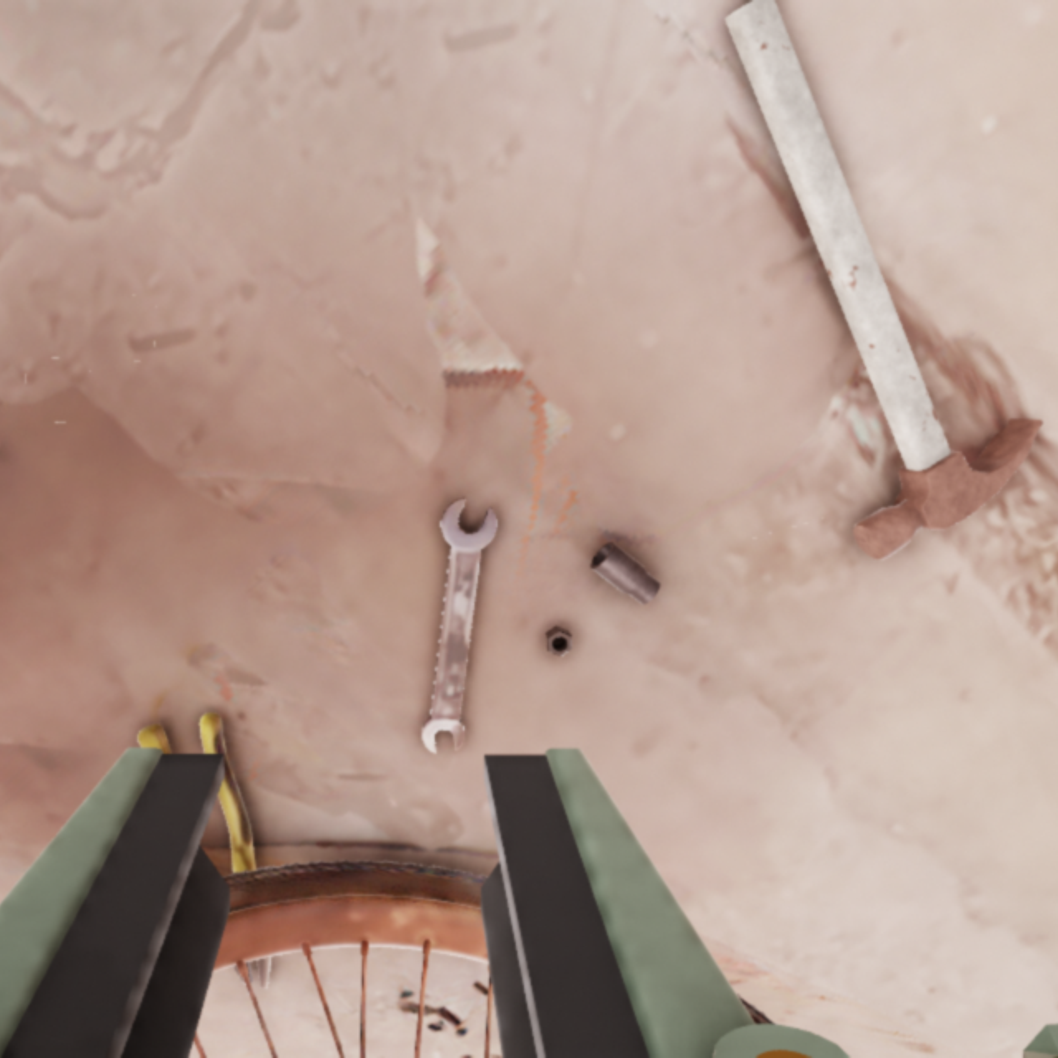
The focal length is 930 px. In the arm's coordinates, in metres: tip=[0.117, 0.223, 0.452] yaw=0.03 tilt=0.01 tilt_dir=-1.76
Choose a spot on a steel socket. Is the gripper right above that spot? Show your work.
Steel socket: at (624, 574)
Spot straight below the gripper: (388, 416)
Gap right in the picture ≈ 0.137 m
Gap up in the picture ≈ -0.088 m
Picture right, in the arm's axes = (cos(yaw), sin(yaw)) = (cos(0.03), sin(0.03)) = (1.000, 0.030)
Picture up, in the arm's axes = (-sin(yaw), cos(yaw)) = (-0.030, 1.000)
Move = gap right · picture right + gap up · picture up = 0.137 · (1.000, 0.030) + (-0.088) · (-0.030, 1.000) = (0.140, -0.084) m
New position = tip + move = (0.117, 0.223) + (0.140, -0.084) = (0.257, 0.139) m
Length of the move = √(0.140² + (-0.084)²) = 0.163 m
Lined up (within 0.02 m)? 0.163 ≥ 0.02, so no
